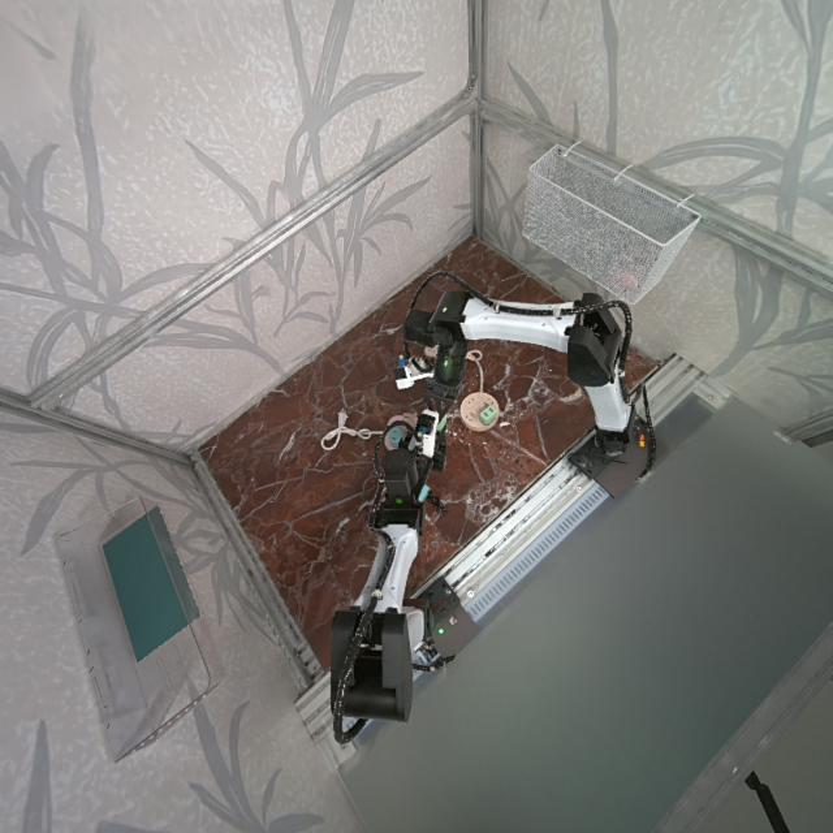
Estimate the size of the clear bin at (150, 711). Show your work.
Physical span ≈ 34.0 cm
Opposite edges: (92, 519), (174, 725)
Span in the image = sqrt((174 - 92)^2 + (725 - 519)^2) = 222 px
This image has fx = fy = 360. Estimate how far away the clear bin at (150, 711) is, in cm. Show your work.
Depth = focal length * physical span / span in the image = 360 * 34.0 / 222 = 55.1 cm
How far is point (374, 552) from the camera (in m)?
0.88
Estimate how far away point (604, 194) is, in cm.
78.1
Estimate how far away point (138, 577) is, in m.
0.58
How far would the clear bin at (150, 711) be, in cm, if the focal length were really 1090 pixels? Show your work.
Depth = focal length * physical span / span in the image = 1090 * 34.0 / 222 = 166.9 cm
